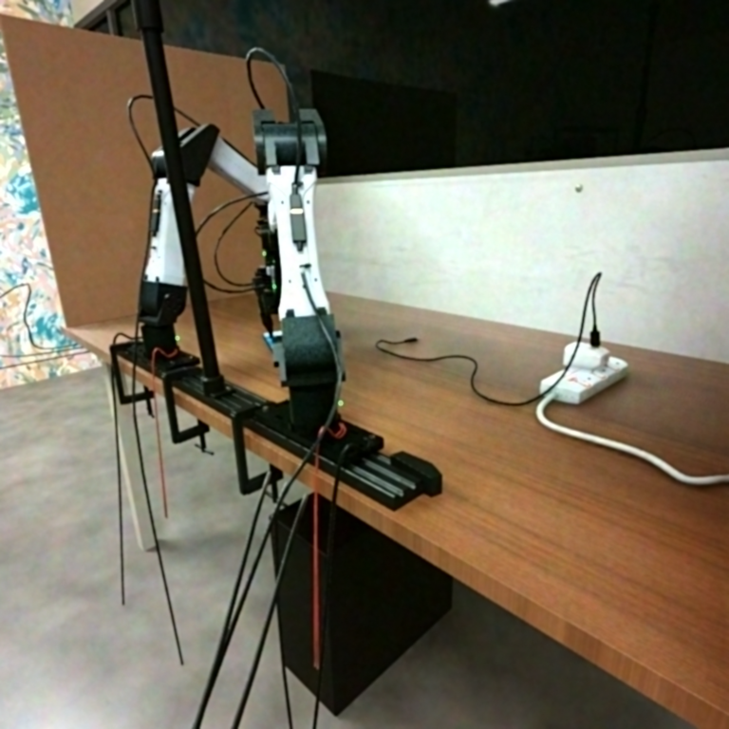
Query: Depth-wise, which is further back, the spot at pixel (278, 455) or the spot at pixel (187, 605)?
A: the spot at pixel (278, 455)
B: the spot at pixel (187, 605)
Result: B
Query: Depth-wise, which is further back, the spot at pixel (361, 587) or the white power cord at (726, 478)?
A: the spot at pixel (361, 587)
B: the white power cord at (726, 478)
Result: A
Query: Depth-wise, which is further back, the spot at pixel (702, 492) or the spot at pixel (652, 304)?
A: the spot at pixel (652, 304)
B: the spot at pixel (702, 492)
Result: A
Query: Depth-wise, which is further back, the spot at pixel (140, 695) or the spot at pixel (351, 288)?
A: the spot at pixel (351, 288)
B: the spot at pixel (140, 695)
Result: A
Query: How far off is the spot at pixel (278, 455) from the white power cord at (726, 478)?
A: 29.5 cm
B: 54.1 cm
C: 98.9 cm
Result: B
Query: distance from the spot at pixel (351, 288) to the spot at pixel (187, 605)?
A: 166.9 cm
B: 106.3 cm
C: 261.8 cm
Result: B
